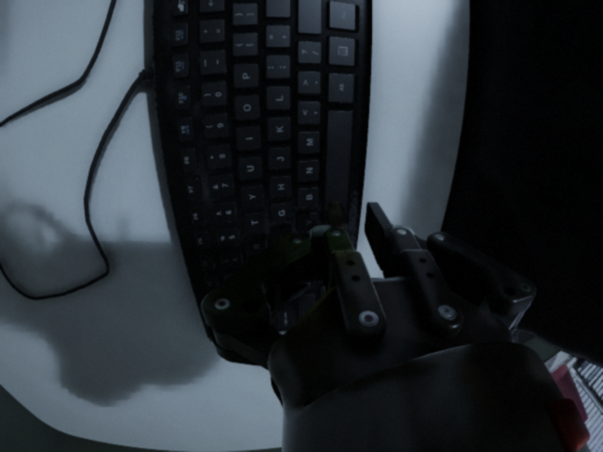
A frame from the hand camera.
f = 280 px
1. Relative to the TCP, is pixel x=460, y=13 off to the right?
Yes
2. Tell me the sideways offset of pixel x=248, y=13 relative to the end effector. (in m) Reply in plain English.
Laterally, pixel x=248, y=13 lies away from the gripper tips by 0.062 m left.
3. How far does the camera sit from pixel x=342, y=197 (m)? Reply in plain English.
From the viewpoint of this photo, pixel x=342, y=197 is 0.195 m away.
4. Sideways distance, fingertips to pixel x=342, y=197 (m)? Reply in plain English.
The sideways correction needed to align the end effector with pixel x=342, y=197 is 0.003 m left.
5. What advance is still needed to bring the fingertips level with pixel x=248, y=13 (m)? Reply in plain English.
The fingertips would draw even with pixel x=248, y=13 after a forward move of 0.010 m.
